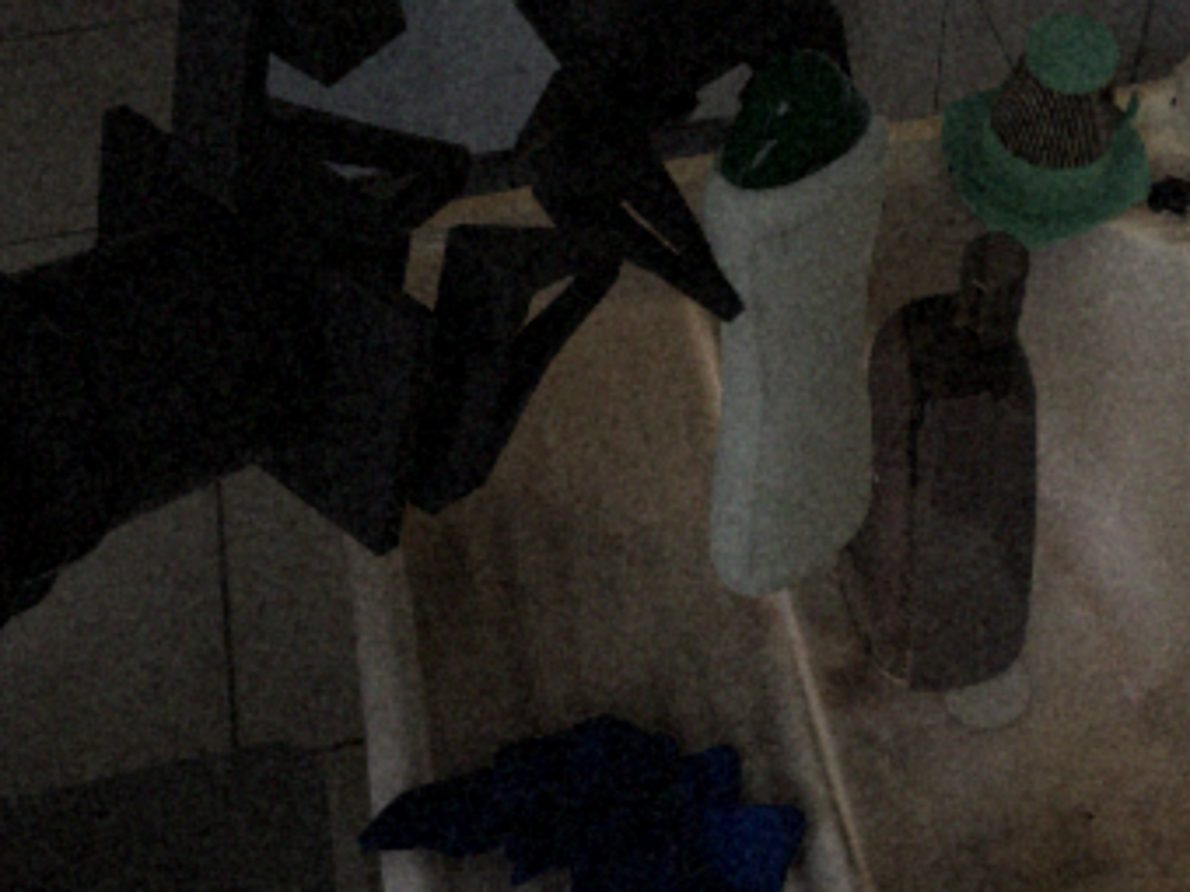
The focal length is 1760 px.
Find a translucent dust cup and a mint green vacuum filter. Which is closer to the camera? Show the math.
Translucent dust cup: at (971, 425), depth: about 82.7 cm
Mint green vacuum filter: at (1041, 138), depth: about 92.0 cm
Comparison: 82.7 < 92.0
Answer: translucent dust cup
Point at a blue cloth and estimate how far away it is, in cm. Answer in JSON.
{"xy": [663, 816], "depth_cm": 73.6}
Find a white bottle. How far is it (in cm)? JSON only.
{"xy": [782, 176], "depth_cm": 58.9}
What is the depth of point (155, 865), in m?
1.36
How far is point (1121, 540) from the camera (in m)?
1.04
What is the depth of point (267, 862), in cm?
136.5
